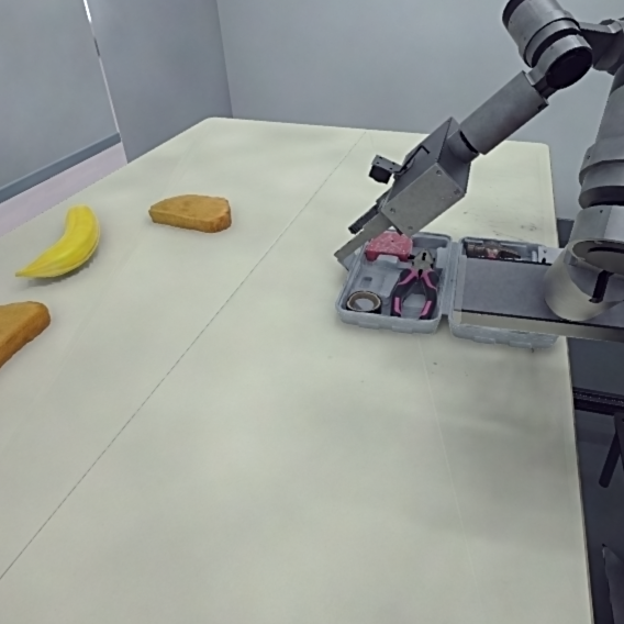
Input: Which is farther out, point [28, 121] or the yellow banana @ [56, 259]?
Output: I'd go with point [28, 121].
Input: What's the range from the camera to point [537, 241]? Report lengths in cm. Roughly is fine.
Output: Close to 73 cm.
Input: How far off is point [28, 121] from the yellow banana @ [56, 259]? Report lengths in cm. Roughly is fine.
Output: I get 81 cm.
